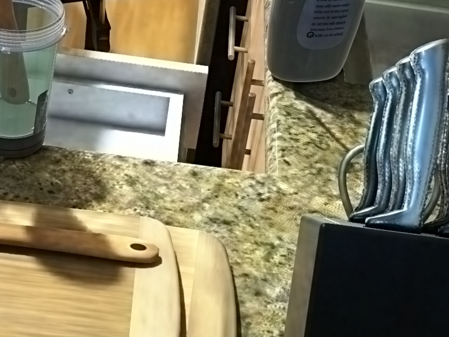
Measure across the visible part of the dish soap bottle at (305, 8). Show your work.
Actual span ≈ 10.9 cm
Endpoints: (271, 1), (360, 19)
Span in the image = √((360 - 271)² + (19 - 1)²) = 91 px
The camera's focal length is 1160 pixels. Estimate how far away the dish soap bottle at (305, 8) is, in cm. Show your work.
Depth = focal length × actual span / span in the image = 1160 × 10.9 / 91 = 138.9 cm
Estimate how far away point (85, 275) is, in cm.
101.9
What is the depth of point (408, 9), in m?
1.89
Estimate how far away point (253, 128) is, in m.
1.83
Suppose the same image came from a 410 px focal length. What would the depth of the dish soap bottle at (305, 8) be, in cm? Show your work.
Depth = focal length × actual span / span in the image = 410 × 10.9 / 91 = 49.1 cm
